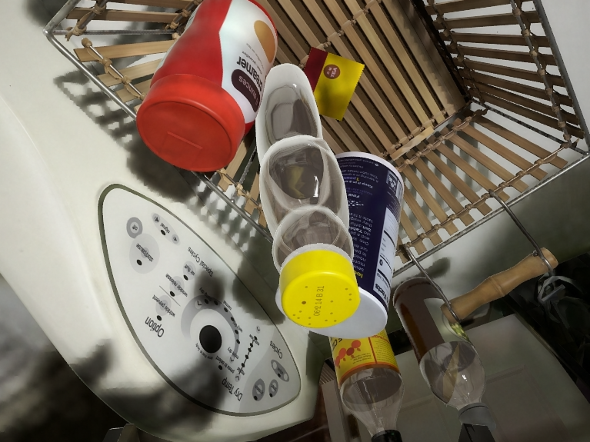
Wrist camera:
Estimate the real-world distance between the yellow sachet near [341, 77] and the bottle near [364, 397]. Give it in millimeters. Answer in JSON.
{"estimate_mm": 315}
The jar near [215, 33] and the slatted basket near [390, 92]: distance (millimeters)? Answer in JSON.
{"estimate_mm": 184}
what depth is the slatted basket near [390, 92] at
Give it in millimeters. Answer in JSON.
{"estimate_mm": 382}
